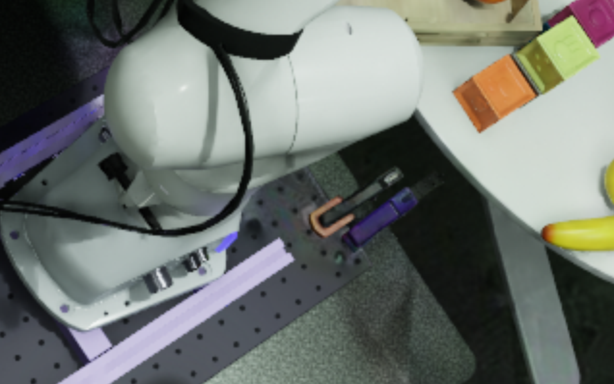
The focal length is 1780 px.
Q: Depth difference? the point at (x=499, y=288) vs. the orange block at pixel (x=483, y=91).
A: roughly 83 cm
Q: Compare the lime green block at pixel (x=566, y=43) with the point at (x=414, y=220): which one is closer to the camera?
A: the lime green block at pixel (x=566, y=43)
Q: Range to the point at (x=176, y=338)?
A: roughly 166 cm
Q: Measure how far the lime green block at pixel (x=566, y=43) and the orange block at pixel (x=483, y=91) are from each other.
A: roughly 10 cm
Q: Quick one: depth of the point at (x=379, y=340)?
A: roughly 176 cm
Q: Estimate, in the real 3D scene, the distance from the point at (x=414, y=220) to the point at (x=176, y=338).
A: roughly 105 cm
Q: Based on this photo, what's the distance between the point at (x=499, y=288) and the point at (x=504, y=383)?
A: roughly 14 cm
